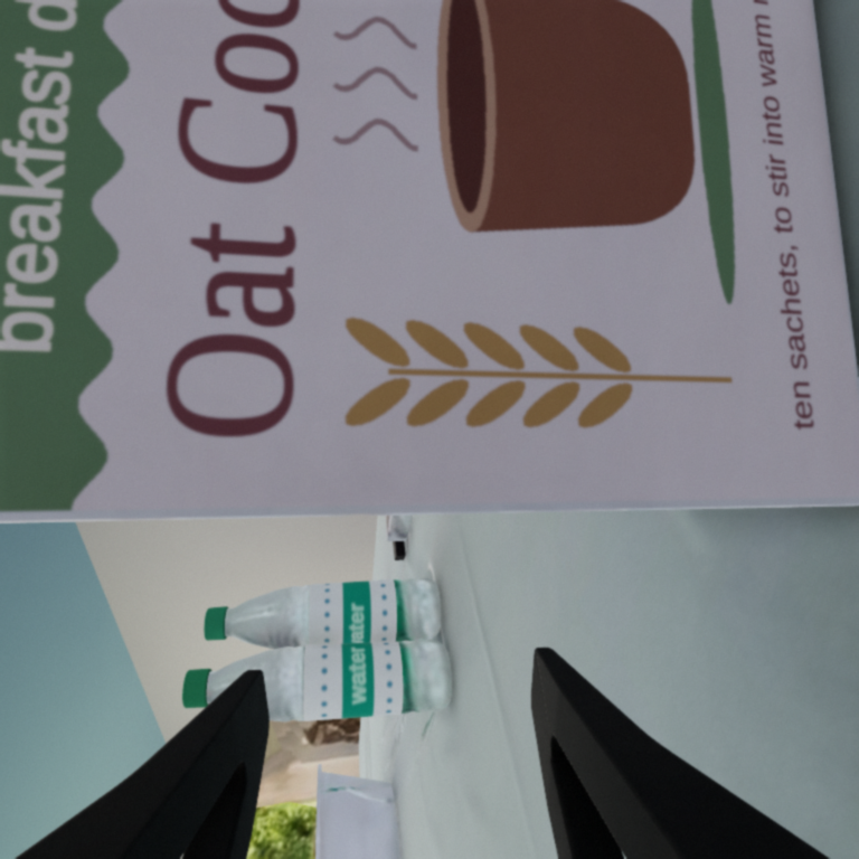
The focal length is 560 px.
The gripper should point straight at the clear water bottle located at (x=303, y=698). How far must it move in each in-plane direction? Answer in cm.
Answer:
9.1 left and 29.8 down
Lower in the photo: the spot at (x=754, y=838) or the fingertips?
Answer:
The spot at (x=754, y=838).
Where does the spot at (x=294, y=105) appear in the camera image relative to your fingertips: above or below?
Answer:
Above.
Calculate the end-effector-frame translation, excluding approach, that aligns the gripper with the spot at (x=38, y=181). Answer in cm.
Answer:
6.0 left and 8.9 up
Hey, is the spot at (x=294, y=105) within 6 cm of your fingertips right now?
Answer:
No.
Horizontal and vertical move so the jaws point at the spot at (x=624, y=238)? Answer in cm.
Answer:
4.7 right and 7.9 up
